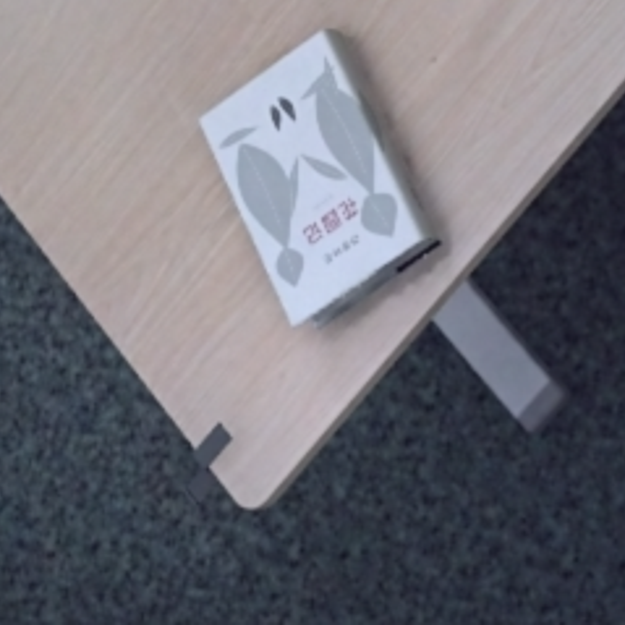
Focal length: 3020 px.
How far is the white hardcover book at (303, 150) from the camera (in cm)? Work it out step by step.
Physical size ≈ 21.5 cm
Endpoints: (265, 70), (371, 292)
Apparent size = √((371 − 265)² + (292 − 70)²) = 246 px
Distance from the camera = focal length × physical size / apparent size = 3020 × 21.5 / 246 = 263.9 cm
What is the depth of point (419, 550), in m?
3.277
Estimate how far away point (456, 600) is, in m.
3.245
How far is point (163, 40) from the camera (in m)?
2.735
